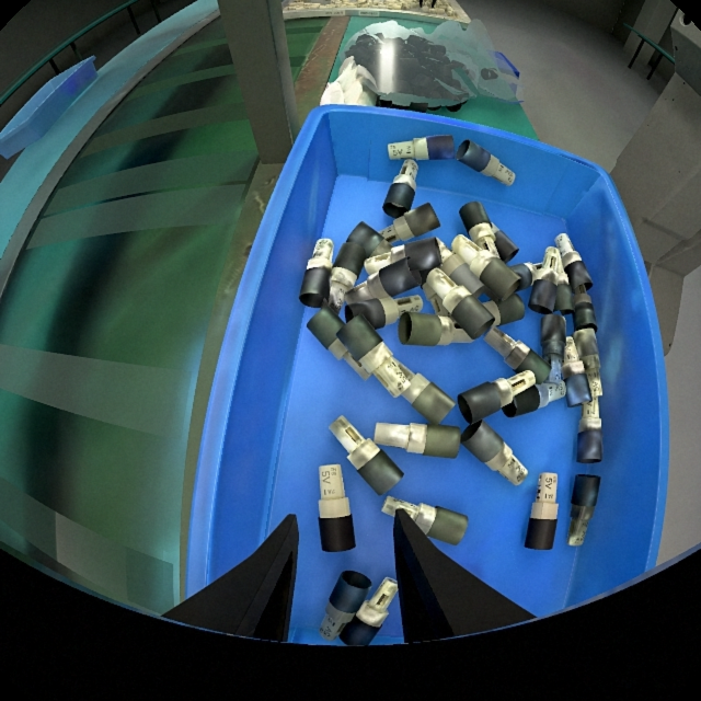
Q: i need the depth for the assembly at <587, 485>
[1] 301 millimeters
[2] 183 millimeters
A: [2] 183 millimeters
Q: Let me know the depth of the cream plastic component at <546, 486>.
[1] 192 millimeters
[2] 318 millimeters
A: [1] 192 millimeters
Q: Distance of the spot at <665, 428> from the lens?
[1] 262 millimeters
[2] 143 millimeters
[3] 78 millimeters
[4] 43 millimeters
A: [2] 143 millimeters
Q: closer to camera: the spot at <674, 286> or the spot at <546, 585>?
[1] the spot at <674, 286>
[2] the spot at <546, 585>
A: [2] the spot at <546, 585>
